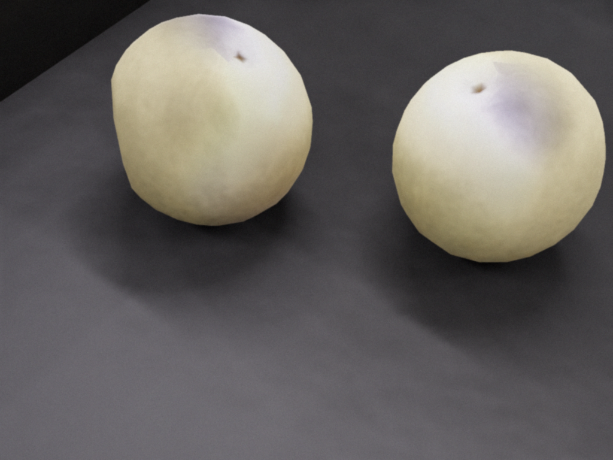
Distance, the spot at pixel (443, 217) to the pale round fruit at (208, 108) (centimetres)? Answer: 10.0 centimeters
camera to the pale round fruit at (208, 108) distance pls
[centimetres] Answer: 52.0 centimeters
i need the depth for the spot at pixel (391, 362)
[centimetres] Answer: 53.4 centimeters
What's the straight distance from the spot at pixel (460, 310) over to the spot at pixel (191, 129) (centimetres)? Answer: 13.1 centimeters
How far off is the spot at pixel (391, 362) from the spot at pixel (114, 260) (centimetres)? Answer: 12.2 centimeters
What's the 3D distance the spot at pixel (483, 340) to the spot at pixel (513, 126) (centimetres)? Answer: 8.8 centimeters
